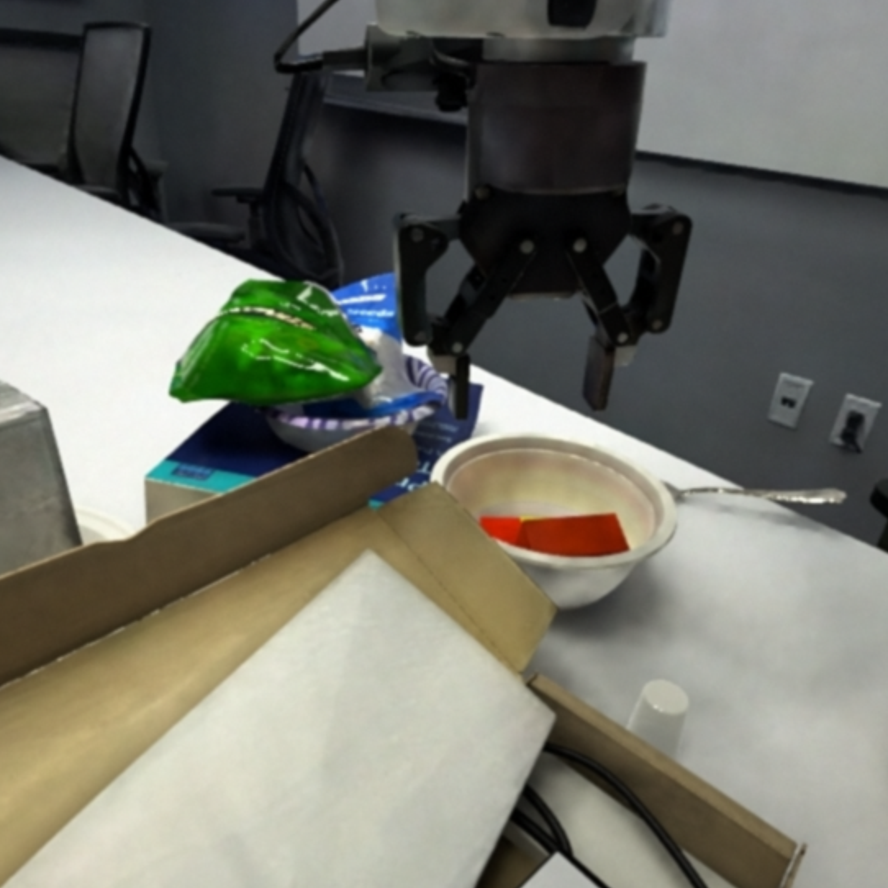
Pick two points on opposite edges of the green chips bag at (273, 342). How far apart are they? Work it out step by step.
True size ≈ 12.6 cm
Edge pixels: (192, 339), (366, 346)
Apparent size = √((366 - 192)² + (346 - 339)²) = 174 px
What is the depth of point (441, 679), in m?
0.297
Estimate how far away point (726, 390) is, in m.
1.711
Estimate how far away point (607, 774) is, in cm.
30.6
